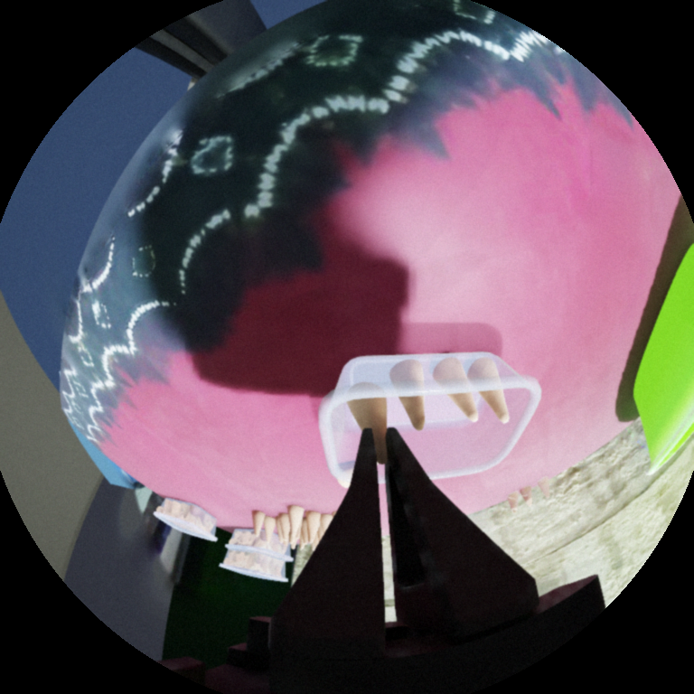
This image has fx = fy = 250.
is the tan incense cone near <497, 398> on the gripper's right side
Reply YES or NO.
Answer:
YES
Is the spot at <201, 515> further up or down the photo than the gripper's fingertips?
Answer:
down
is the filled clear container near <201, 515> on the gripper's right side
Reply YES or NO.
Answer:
NO
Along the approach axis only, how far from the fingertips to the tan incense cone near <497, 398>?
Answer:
14mm
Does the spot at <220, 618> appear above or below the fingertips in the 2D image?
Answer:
below
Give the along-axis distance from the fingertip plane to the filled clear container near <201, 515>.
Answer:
32mm
